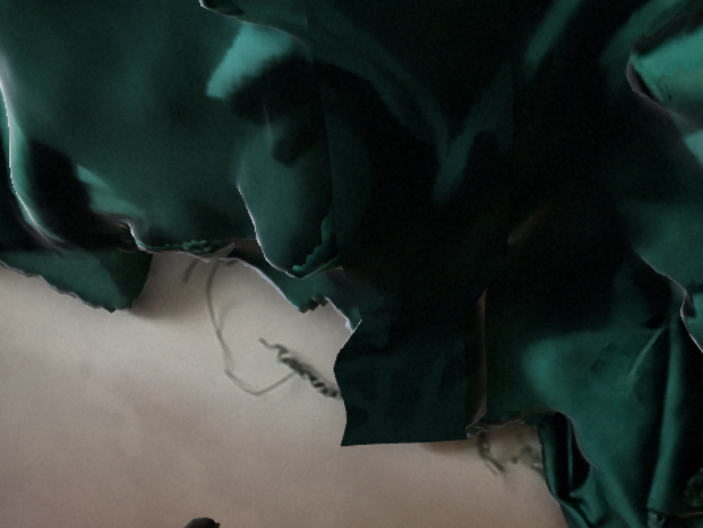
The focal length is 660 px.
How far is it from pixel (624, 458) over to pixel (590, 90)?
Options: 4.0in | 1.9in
4.0in
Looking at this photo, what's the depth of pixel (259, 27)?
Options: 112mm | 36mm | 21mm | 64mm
112mm
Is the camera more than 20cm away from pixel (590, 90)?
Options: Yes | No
No
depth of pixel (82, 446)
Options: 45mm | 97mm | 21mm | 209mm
209mm
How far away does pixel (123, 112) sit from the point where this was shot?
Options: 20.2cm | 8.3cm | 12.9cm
12.9cm
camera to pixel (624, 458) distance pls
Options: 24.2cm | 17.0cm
17.0cm
